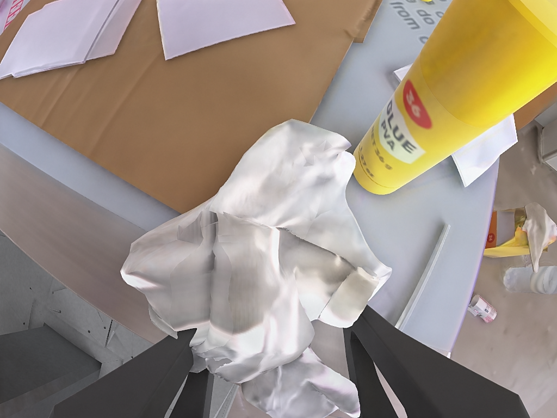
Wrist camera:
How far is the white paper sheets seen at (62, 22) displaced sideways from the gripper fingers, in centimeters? left: 17.2
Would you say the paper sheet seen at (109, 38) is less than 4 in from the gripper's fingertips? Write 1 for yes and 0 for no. 0
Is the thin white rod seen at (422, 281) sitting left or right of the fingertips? right
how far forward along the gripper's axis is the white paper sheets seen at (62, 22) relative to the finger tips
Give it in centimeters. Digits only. 12.0
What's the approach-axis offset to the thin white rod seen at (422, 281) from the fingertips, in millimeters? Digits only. 15
